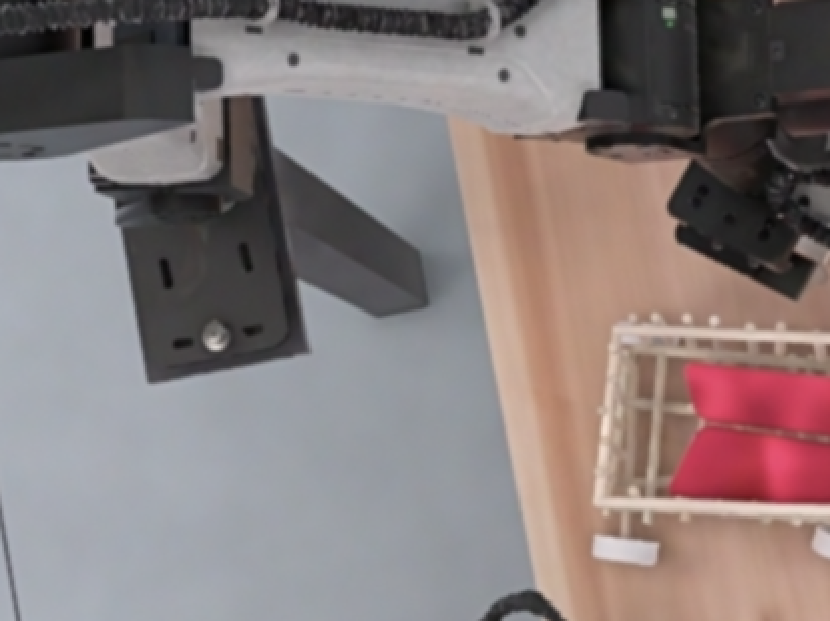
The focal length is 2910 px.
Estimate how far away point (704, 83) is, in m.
1.178
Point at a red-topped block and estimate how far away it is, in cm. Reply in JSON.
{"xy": [816, 398], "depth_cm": 133.6}
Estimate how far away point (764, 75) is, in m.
1.166
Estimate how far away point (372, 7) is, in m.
1.034
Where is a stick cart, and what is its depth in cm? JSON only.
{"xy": [632, 551], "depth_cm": 137.6}
